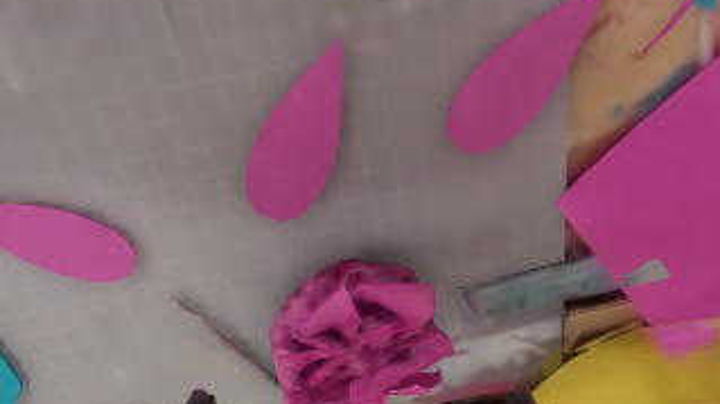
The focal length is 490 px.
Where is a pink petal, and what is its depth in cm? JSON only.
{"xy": [301, 170], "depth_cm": 16.4}
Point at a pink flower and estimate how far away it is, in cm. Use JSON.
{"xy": [350, 373], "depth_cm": 17.1}
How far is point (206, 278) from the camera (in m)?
0.185
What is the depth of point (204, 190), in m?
0.169
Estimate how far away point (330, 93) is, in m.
0.154
